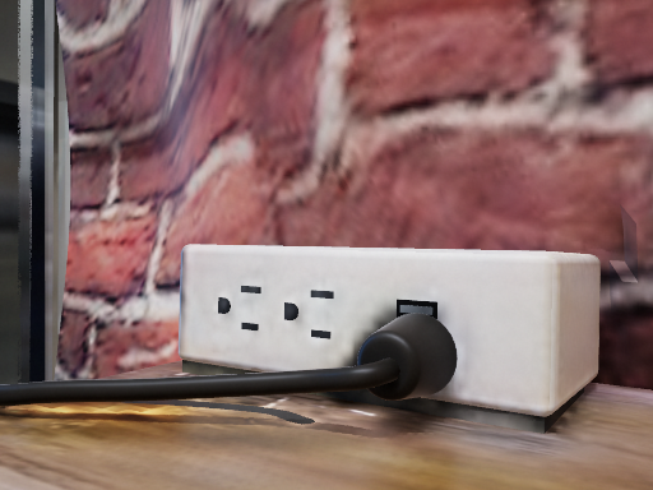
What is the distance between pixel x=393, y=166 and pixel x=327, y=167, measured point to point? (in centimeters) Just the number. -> 4.7
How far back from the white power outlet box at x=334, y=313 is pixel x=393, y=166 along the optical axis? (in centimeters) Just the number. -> 8.3
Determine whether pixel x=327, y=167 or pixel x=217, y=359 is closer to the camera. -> pixel x=217, y=359
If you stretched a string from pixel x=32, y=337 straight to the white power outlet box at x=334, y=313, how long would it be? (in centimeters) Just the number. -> 141.2
